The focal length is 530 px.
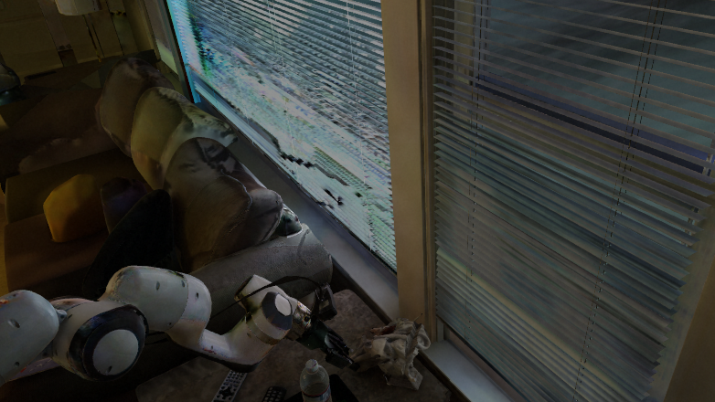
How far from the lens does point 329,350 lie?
1.268 metres

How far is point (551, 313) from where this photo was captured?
98.9 centimetres

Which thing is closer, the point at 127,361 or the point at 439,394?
the point at 127,361

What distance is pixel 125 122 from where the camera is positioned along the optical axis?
2517mm

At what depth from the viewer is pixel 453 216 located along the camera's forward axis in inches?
45.67

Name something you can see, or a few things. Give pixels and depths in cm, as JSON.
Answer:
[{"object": "yellow pillow", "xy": [64, 216], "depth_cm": 207.9}, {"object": "clear water bottle", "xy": [322, 397], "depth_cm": 115.2}, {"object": "crumpled white cloth", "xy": [389, 350], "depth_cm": 126.6}, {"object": "big window blind", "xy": [339, 167], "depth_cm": 168.9}]

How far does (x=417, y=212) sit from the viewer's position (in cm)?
126.8

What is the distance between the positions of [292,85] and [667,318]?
4.462 ft

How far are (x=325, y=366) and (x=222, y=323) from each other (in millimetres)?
310

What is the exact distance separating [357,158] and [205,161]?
562 millimetres

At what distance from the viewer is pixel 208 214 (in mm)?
1602

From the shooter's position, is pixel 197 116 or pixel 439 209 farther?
pixel 197 116

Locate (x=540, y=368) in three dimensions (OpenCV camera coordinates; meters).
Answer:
(0.374, 0.342, 1.067)

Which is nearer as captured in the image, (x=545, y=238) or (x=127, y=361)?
(x=127, y=361)

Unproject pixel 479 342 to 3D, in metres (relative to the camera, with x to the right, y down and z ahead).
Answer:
(0.293, 0.339, 1.260)

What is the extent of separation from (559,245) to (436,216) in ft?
1.209

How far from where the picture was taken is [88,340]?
777mm

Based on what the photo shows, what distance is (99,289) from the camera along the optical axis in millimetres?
1511
